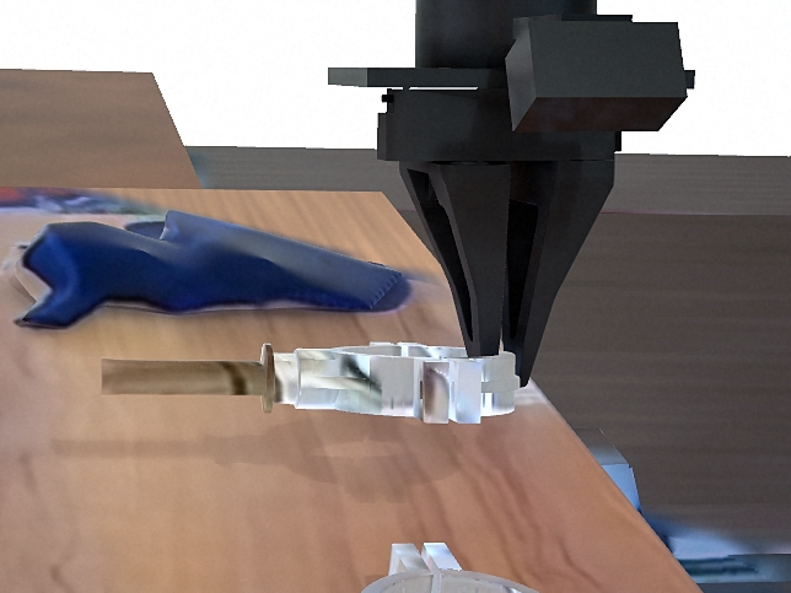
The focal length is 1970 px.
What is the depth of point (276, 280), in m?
0.831
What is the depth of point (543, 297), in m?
0.617
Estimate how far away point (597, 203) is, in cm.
60.4
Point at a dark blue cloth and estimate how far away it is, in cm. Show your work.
Location: (166, 265)
Endpoints: (14, 274), (346, 255)
Span in the image = sqrt((346 - 14)^2 + (274 - 255)^2) = 333 px
Physical span: about 15.1 cm
Depth = focal length * physical span / span in the image = 1970 * 15.1 / 333 = 89.3 cm
